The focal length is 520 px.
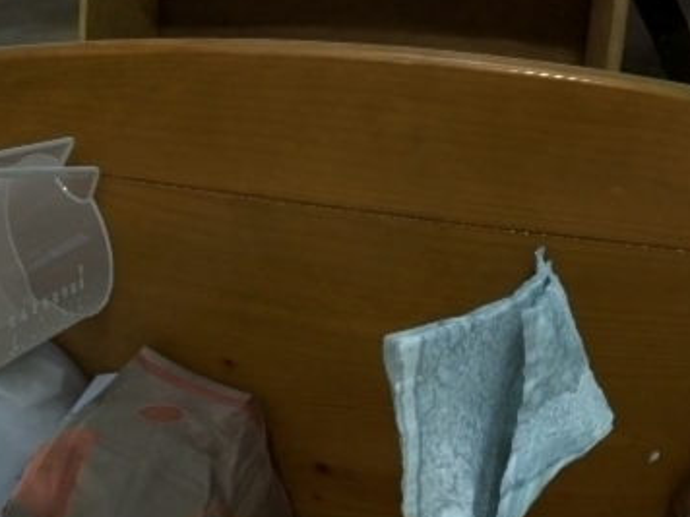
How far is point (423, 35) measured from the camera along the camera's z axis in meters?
0.463

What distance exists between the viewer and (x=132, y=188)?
12.98 inches

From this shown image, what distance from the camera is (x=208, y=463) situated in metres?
0.300

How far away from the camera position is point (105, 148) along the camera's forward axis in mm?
325

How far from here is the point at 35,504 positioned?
256 mm

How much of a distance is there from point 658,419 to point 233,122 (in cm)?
31.9

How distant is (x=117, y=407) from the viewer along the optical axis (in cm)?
31.1

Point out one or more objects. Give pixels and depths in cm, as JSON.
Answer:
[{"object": "clear plastic measuring jug", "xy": [45, 256], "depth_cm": 30.4}, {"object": "light blue towel", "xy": [477, 388], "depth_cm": 9.3}]

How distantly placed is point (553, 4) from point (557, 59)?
5.3 cm

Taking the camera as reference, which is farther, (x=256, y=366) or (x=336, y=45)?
(x=256, y=366)

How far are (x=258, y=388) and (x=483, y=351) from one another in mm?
292

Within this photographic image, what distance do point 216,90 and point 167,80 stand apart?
3.6cm

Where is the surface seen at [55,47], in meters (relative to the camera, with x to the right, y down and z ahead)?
(-0.215, -0.137, 0.315)

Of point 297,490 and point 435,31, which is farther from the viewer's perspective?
point 435,31

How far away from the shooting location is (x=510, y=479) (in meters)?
0.097

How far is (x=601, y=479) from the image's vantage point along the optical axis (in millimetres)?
314

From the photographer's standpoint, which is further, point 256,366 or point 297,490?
point 297,490

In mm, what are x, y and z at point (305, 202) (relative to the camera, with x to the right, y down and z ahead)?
(-23, -31, 293)
